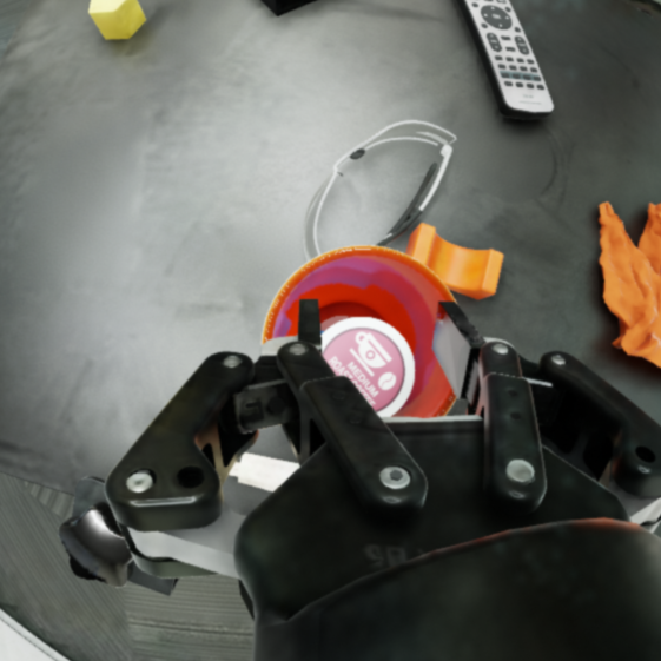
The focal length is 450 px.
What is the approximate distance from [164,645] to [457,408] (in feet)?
4.206

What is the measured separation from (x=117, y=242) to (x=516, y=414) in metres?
0.291

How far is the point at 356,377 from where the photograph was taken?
20.4cm

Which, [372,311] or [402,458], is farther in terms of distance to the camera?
[372,311]

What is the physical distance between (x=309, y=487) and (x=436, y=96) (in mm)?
331

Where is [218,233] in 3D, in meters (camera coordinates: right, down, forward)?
(-0.077, -0.068, 0.297)

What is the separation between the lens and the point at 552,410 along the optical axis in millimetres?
126

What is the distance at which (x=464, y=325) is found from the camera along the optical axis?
148 millimetres

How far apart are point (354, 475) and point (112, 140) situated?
1.080 feet

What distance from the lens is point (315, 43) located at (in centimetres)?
31.3

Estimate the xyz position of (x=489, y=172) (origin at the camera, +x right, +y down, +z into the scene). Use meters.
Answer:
(0.122, -0.121, 0.313)

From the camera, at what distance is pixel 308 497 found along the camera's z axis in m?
0.079

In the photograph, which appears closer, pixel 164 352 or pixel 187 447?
pixel 187 447

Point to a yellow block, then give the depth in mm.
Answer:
(117, 22), 280 mm

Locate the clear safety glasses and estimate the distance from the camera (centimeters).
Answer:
[311, 215], 27.0 centimeters

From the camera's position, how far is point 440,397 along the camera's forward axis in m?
0.194

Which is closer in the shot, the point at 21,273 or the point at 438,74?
the point at 21,273

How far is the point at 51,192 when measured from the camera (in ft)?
0.957

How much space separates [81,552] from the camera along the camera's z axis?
187 millimetres
